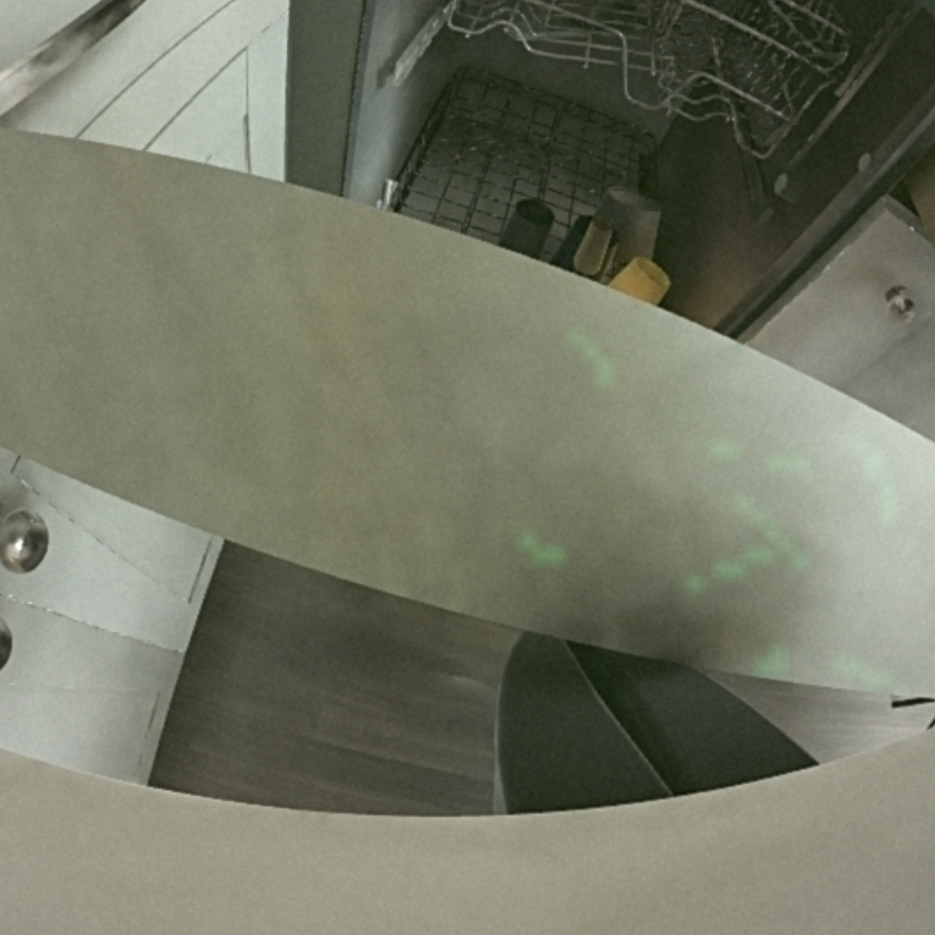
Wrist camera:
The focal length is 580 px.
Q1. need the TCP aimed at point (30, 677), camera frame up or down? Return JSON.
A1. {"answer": "down"}

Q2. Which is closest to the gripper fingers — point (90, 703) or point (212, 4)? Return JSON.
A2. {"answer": "point (212, 4)"}

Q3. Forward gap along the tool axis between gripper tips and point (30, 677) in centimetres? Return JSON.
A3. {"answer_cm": 12.6}

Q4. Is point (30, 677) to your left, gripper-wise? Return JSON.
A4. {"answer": true}

